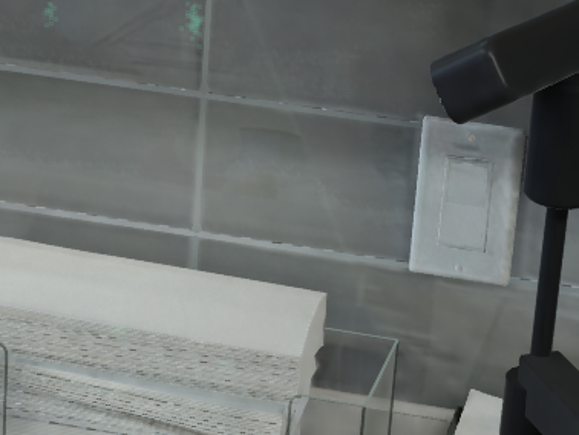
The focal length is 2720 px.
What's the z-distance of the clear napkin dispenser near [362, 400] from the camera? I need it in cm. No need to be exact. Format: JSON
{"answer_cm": 190}
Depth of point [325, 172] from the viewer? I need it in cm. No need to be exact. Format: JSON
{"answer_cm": 187}
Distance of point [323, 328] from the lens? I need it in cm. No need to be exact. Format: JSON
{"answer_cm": 186}
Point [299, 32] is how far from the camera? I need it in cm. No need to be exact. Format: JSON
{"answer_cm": 184}
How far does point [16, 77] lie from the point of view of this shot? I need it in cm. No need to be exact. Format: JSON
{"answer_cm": 190}
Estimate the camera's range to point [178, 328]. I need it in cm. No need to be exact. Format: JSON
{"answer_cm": 180}
